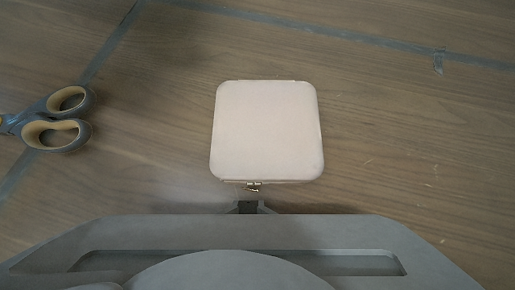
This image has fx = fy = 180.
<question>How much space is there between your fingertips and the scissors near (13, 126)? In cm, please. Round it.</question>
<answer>Around 27 centimetres</answer>
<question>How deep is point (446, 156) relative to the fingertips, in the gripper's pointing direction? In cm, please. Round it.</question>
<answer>Around 3 centimetres</answer>
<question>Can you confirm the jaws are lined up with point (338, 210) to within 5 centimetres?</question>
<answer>No</answer>
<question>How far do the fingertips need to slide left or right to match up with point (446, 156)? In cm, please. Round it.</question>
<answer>Right 22 centimetres</answer>
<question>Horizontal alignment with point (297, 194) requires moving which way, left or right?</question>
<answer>Right</answer>
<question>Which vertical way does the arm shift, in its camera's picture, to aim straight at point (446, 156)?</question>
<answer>Up</answer>
